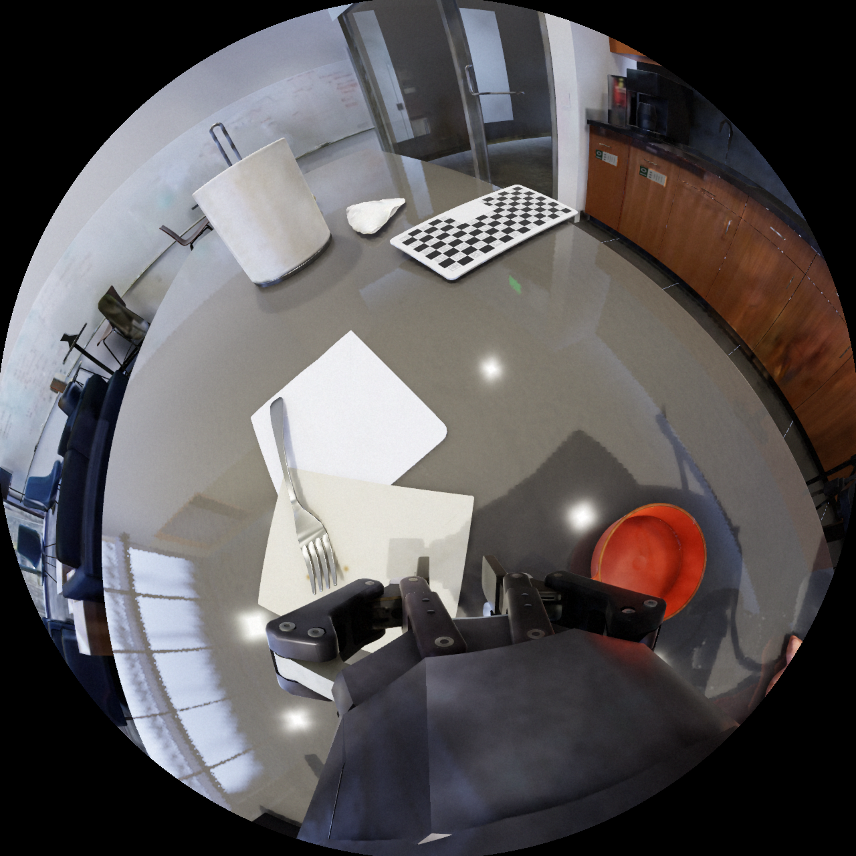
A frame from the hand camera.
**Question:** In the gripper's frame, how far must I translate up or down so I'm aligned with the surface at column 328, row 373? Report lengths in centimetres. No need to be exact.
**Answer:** 15 centimeters up

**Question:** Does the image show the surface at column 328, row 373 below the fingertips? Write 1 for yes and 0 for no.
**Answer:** 0

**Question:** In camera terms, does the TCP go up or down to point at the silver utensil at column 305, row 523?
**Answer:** up

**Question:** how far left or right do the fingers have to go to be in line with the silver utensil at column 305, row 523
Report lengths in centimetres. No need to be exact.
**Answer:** 11 centimeters left

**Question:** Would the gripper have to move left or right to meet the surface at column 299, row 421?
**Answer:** left

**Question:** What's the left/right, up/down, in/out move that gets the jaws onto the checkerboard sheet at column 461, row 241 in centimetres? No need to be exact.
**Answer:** 3 centimeters right, 34 centimeters up, 12 centimeters forward

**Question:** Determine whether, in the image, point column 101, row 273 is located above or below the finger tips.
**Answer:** above

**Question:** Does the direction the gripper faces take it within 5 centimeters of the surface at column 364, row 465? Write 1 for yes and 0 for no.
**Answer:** 0

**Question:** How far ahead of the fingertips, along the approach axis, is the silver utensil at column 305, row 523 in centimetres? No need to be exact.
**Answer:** 5 centimeters

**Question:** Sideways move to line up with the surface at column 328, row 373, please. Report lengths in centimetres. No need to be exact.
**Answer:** 12 centimeters left

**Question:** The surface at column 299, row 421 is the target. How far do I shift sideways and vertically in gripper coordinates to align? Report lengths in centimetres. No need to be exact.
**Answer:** 14 centimeters left, 10 centimeters up

